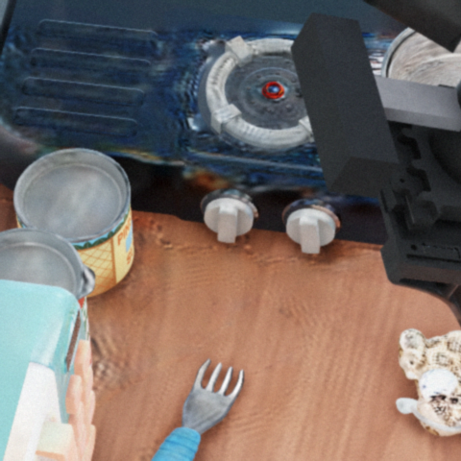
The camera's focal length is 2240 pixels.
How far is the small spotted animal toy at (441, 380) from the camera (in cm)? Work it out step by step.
Physical span ≈ 5.8 cm
Endpoints: (439, 435), (443, 335)
Span in the image = √((443 − 439)² + (435 − 335)²) = 100 px
Depth = focal length × physical span ÷ span in the image = 2240 × 5.8 ÷ 100 = 129.9 cm
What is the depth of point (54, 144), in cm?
129.8
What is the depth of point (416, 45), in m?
1.31
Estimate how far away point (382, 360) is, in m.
1.26
